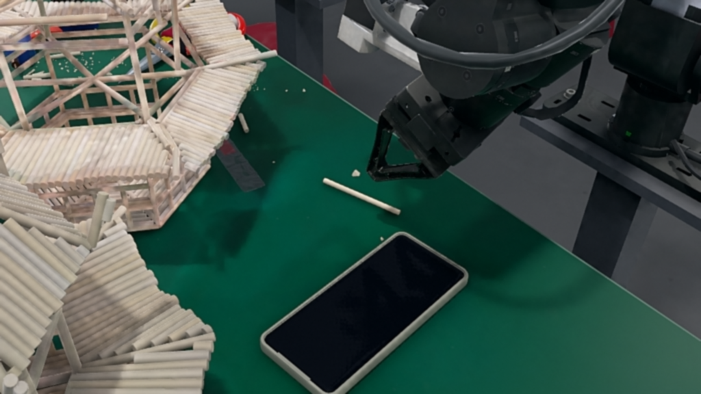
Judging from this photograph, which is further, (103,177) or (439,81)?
(103,177)

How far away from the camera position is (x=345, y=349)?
1.667 ft

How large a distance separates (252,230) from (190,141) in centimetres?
12.9

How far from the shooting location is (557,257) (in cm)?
59.8

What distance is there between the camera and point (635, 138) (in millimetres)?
666

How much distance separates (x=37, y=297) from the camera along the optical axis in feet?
0.95

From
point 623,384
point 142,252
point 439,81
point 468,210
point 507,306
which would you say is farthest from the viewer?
point 468,210

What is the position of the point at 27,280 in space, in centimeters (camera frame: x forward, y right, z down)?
(29.1, -13.1, 3.4)

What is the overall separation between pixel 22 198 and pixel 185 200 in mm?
313

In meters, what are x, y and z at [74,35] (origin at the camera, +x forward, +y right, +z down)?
(0.649, -0.250, -0.147)

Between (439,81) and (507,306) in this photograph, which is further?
(507,306)

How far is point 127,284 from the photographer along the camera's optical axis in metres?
0.41

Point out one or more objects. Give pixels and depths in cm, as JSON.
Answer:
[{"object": "wooden stick pavilion model", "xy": [111, 148], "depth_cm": 50.3}, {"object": "black smartphone", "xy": [328, 352], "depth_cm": 50.5}]

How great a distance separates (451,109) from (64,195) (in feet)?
1.03

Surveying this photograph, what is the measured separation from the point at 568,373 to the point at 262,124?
390 mm

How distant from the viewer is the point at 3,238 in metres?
0.29

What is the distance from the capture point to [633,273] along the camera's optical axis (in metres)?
1.59

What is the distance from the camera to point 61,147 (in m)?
0.50
